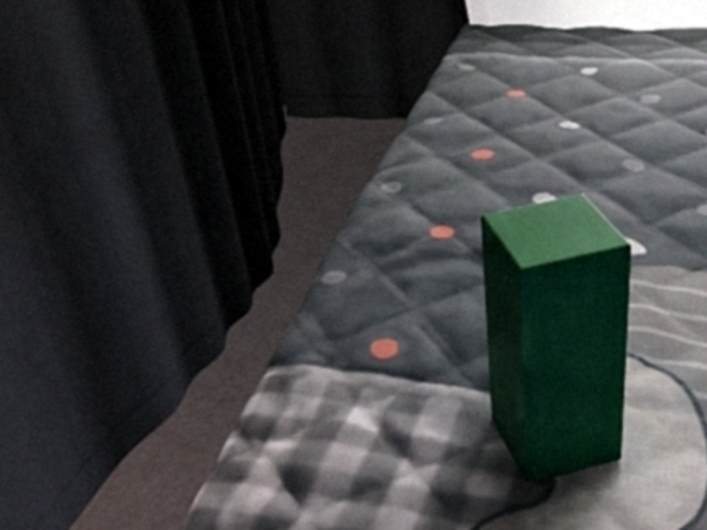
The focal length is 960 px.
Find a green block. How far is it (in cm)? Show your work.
Pixel: (575, 427)
Edges: (553, 200), (568, 473)
Apparent span = √((568 − 553)² + (473 − 200)²) = 273 px
Physical span ≈ 7.2 cm
Depth = focal length × physical span ÷ apparent span = 960 × 7.2 ÷ 273 = 25.3 cm
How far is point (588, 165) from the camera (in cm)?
39.6
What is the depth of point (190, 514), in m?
0.251
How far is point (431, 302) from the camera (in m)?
0.322
